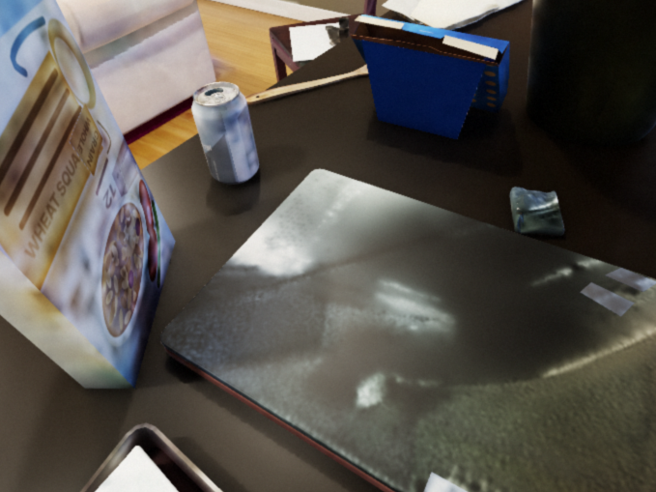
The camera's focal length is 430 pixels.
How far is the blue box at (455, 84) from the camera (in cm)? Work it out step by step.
True size ≈ 19.5 cm
Opposite edges: (367, 69), (506, 94)
Apparent size = √((506 - 367)² + (94 - 69)²) = 141 px
Depth = focal length × true size / apparent size = 430 × 19.5 / 141 = 59.5 cm
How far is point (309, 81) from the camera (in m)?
0.754
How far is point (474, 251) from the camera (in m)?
0.438
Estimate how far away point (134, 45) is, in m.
1.845
